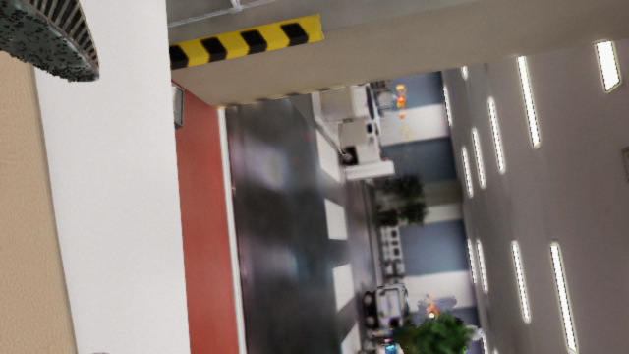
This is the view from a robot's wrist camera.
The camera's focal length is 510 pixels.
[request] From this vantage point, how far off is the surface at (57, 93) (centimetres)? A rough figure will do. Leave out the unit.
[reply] 42
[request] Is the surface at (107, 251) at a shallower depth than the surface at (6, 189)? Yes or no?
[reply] no
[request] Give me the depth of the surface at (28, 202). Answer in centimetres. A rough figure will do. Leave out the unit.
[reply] 36
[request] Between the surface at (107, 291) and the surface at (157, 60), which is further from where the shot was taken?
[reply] surface at (157, 60)
